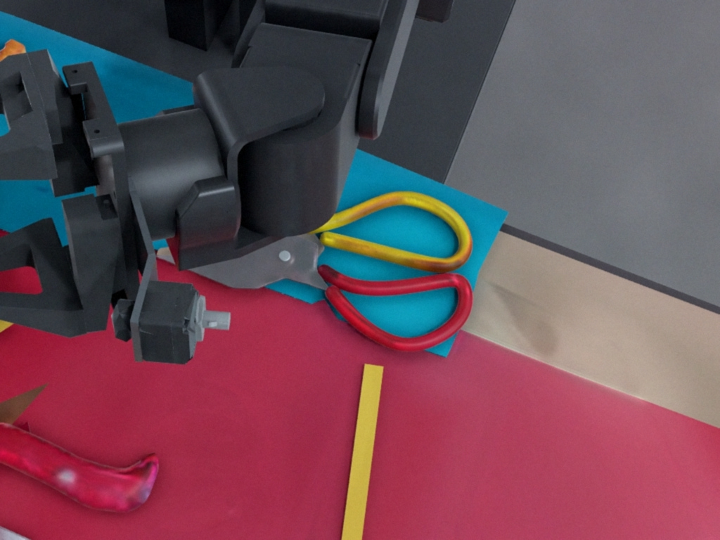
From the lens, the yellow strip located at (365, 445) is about 75.2 cm away.
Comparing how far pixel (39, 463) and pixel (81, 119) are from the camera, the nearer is pixel (81, 119).
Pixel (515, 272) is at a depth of 80.6 cm.
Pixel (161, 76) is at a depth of 84.4 cm.
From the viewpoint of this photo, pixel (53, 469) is 72.1 cm away.
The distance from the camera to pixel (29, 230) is 57.4 cm.
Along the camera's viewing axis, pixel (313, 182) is 54.7 cm out.
